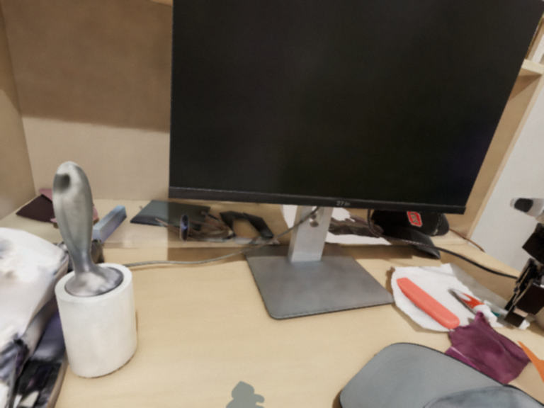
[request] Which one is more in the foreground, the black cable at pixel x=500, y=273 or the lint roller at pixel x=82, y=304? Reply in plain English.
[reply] Closer: the lint roller
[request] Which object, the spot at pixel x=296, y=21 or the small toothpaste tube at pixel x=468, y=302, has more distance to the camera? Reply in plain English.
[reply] Farther: the small toothpaste tube at pixel x=468, y=302
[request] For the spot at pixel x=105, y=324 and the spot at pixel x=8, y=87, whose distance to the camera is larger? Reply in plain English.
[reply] I'd go with the spot at pixel x=8, y=87.
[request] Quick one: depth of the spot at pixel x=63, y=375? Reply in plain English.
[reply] It's 27.7 cm away.
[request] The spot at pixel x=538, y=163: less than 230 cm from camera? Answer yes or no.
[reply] Yes.
